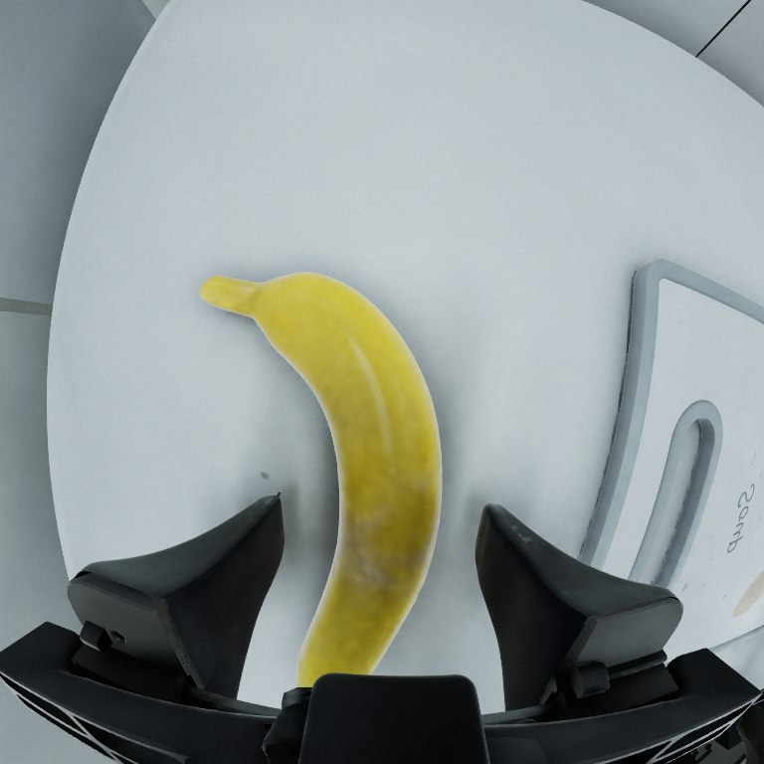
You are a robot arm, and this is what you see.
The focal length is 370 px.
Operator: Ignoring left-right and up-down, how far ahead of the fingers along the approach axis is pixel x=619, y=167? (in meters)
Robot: 0.046 meters.
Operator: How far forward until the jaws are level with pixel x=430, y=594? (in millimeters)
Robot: 15 millimeters.
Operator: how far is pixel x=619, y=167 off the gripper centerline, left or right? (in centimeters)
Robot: Right: 11.0 centimeters.
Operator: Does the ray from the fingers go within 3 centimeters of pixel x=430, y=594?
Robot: No.
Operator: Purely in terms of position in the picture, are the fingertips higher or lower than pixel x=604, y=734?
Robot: Higher.
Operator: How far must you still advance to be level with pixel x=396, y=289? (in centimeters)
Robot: 3.4 centimeters.
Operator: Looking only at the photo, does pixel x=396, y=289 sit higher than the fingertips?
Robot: Yes.
